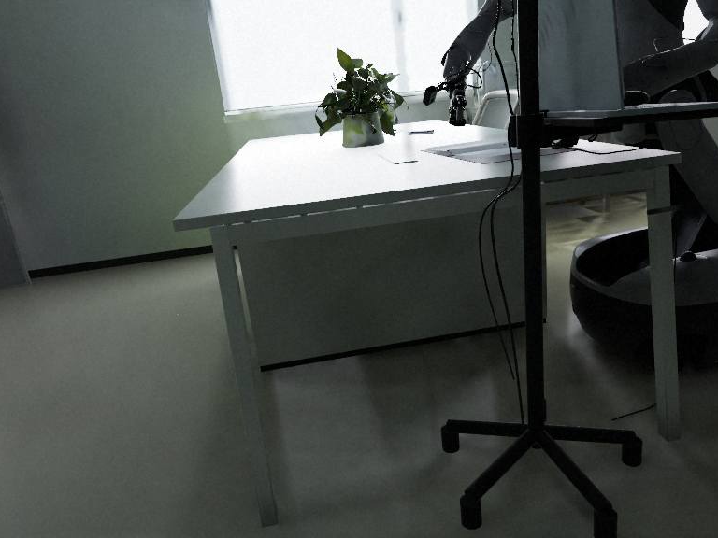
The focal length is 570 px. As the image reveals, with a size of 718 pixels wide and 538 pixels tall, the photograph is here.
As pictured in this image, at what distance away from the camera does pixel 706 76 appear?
5.615ft

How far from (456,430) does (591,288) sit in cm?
72.9

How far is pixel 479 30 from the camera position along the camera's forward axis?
199.7 centimetres

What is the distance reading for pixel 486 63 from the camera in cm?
359.0

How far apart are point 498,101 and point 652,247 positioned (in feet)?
6.447

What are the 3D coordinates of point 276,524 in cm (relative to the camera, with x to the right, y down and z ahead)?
(-19.4, 60.2, 135.4)

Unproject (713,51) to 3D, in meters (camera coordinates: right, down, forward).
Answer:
(0.872, -0.535, 1.364)

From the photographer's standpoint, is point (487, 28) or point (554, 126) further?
point (487, 28)

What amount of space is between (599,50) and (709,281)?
94.5 centimetres

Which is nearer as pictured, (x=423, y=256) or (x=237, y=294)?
(x=237, y=294)

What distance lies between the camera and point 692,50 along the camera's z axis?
1.376 metres

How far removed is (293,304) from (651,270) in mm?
1192

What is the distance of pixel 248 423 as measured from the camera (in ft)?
4.301

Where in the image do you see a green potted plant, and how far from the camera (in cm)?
(366, 129), 232.4 cm

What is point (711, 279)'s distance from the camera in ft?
5.317

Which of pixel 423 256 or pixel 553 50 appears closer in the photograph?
pixel 553 50

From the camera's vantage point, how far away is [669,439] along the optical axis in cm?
145.5

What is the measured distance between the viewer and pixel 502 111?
306.5 cm
